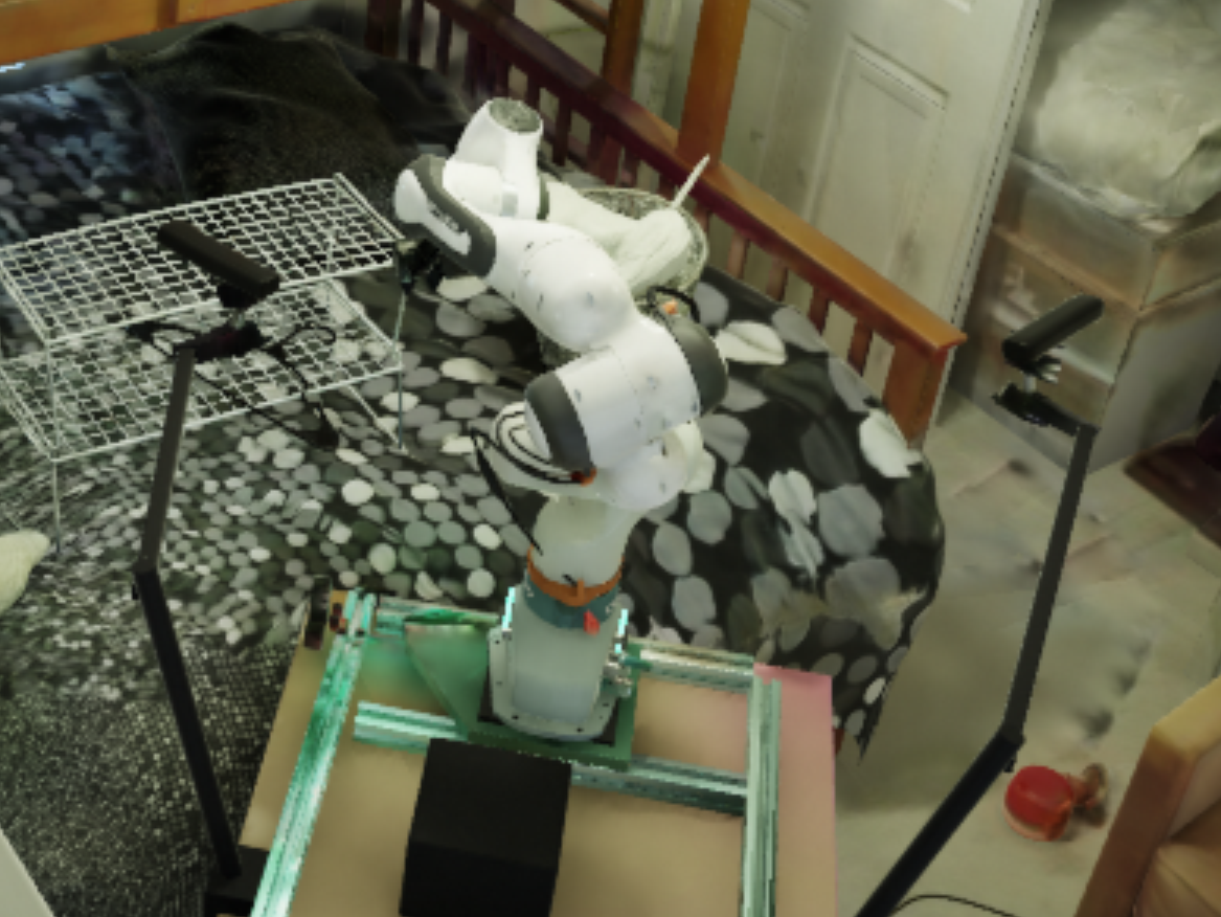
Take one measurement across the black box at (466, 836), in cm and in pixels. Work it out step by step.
True span: about 16.9 cm
Opposite edges: (411, 825), (561, 855)
Apparent span = sqrt((561 - 411)^2 + (855 - 825)^2) = 153 px
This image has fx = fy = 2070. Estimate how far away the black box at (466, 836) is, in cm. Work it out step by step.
Depth = focal length * true span / apparent span = 2070 * 16.9 / 153 = 228.6 cm
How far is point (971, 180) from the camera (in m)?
4.138
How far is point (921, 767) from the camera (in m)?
3.692
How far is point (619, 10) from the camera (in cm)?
373.9
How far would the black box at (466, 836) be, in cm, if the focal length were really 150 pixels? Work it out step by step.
Depth = focal length * true span / apparent span = 150 * 16.9 / 153 = 16.6 cm
